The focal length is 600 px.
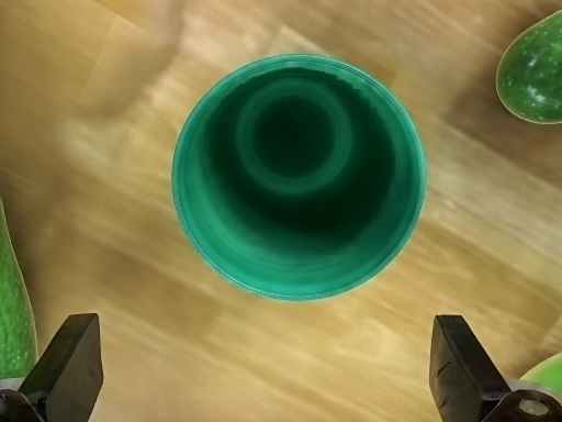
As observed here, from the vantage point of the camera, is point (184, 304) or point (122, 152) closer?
point (122, 152)

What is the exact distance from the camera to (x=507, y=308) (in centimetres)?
28.0

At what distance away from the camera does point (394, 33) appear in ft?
0.804

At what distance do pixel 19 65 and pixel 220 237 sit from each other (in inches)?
4.82

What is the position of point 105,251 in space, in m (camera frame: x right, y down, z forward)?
(-0.079, 0.018, 0.272)

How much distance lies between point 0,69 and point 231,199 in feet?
0.371

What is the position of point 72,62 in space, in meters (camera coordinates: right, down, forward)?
(-0.086, -0.061, 0.248)

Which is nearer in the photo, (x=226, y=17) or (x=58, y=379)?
(x=58, y=379)

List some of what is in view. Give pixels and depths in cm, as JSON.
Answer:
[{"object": "dark green cup", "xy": [299, 222], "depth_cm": 23.8}]

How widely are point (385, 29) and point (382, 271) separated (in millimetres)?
106

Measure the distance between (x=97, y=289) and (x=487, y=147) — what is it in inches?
7.32

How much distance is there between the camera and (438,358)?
145mm

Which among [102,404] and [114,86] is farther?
[102,404]

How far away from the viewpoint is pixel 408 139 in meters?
0.177

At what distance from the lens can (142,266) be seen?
0.275 metres

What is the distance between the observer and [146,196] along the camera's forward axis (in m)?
0.265

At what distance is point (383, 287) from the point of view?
0.910 ft

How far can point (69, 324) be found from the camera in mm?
148
